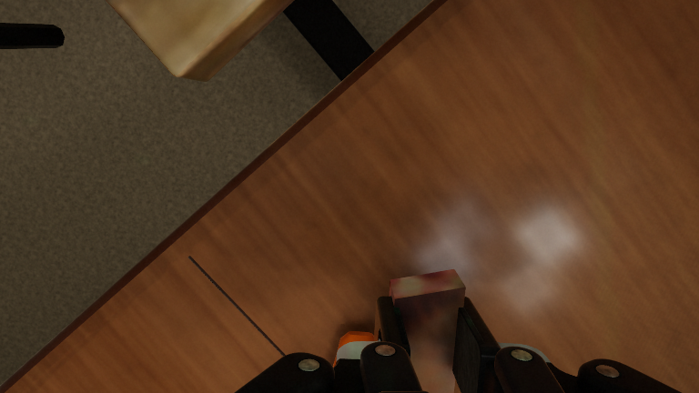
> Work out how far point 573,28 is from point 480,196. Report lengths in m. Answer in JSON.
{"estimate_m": 0.067}
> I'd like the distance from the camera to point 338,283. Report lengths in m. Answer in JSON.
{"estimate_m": 0.188}
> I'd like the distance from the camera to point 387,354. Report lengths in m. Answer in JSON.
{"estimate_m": 0.114}
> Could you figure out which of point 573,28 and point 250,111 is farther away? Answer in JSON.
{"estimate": "point 250,111"}
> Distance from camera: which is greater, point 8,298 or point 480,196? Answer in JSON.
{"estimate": "point 8,298"}
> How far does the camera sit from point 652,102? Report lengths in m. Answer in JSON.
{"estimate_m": 0.172}
